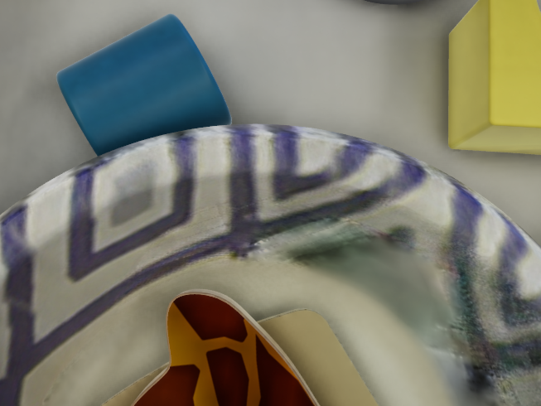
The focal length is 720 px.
camera range to the yellow block @ <519, 86> (metres) = 0.148
farther object (the point at <21, 306> | the point at <258, 61>) = point at <258, 61>
estimated depth of the point at <193, 133> (metres) = 0.138
distance camera to the point at <124, 261> (metres) = 0.151
depth of the point at <241, 27> (metres) = 0.178
